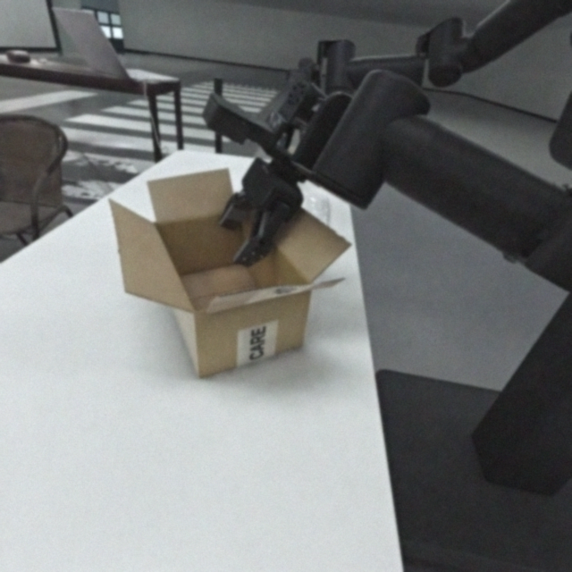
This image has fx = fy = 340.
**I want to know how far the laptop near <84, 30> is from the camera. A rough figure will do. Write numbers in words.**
One hundred forty-one centimetres

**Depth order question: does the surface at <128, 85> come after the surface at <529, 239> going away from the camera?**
Yep

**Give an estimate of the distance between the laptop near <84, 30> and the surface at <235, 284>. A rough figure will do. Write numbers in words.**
One hundred fifty-four centimetres

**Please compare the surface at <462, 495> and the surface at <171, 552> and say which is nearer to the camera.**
The surface at <171, 552>

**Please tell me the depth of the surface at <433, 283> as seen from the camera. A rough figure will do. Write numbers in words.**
Two hundred eighteen centimetres

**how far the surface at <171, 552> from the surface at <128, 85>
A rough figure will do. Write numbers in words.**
One hundred seventy-seven centimetres

